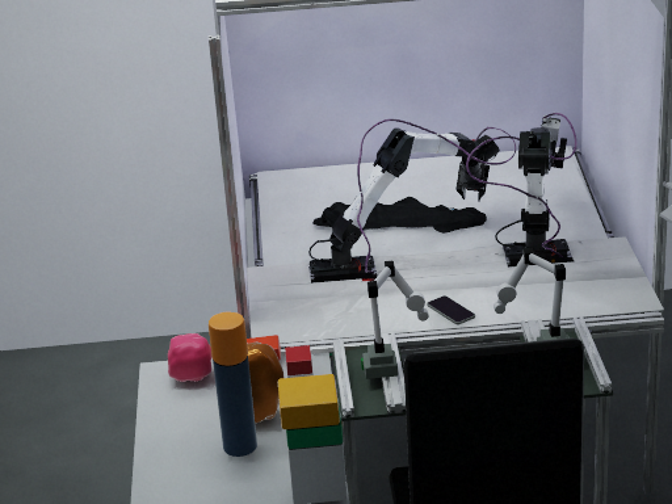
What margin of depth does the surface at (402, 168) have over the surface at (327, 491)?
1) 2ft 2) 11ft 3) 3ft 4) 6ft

3

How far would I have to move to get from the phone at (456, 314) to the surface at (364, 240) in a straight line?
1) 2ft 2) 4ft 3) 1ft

1

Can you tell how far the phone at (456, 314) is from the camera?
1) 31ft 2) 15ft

2

